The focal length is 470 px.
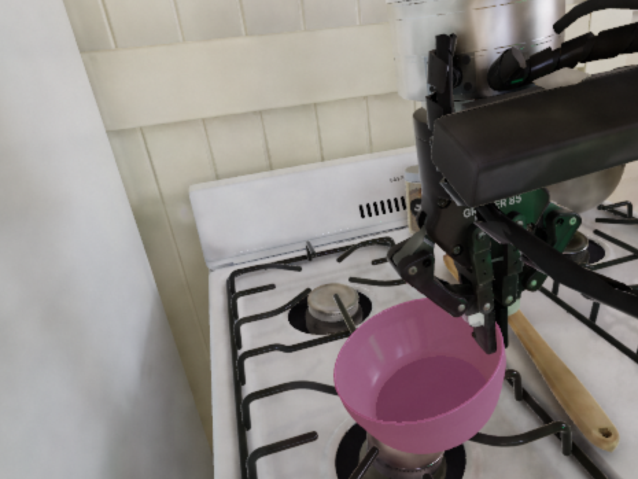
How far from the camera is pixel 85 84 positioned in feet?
1.888

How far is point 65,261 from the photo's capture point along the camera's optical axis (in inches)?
15.55

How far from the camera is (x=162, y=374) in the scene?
620 millimetres

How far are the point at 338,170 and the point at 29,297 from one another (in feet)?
1.439

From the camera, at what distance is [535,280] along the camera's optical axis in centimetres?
29.6

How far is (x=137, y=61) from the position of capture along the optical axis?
64.3 cm

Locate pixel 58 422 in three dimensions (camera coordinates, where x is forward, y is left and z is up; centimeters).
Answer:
(32.2, 16.2, -11.8)

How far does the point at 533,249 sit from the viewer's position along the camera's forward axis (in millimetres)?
160

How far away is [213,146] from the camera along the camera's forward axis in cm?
72.2

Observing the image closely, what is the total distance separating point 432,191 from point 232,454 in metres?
0.250

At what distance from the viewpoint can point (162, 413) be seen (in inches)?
22.70

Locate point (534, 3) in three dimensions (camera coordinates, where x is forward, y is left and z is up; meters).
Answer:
(0.198, -0.097, 0.104)
